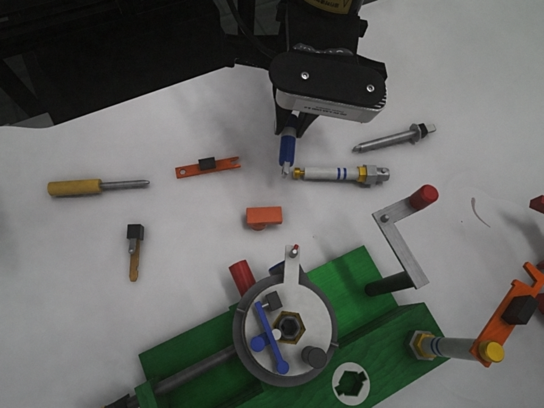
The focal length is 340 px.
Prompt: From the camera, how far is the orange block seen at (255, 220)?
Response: about 353 millimeters

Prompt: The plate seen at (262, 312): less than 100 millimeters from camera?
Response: no

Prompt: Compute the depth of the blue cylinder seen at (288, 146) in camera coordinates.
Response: about 352 millimeters

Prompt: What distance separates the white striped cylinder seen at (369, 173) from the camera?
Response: about 385 millimeters

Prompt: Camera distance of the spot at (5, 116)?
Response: about 1210 millimeters

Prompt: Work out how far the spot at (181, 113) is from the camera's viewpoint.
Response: about 416 millimeters

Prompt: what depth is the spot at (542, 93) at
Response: about 481 millimeters

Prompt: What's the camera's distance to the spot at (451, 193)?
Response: about 413 millimeters

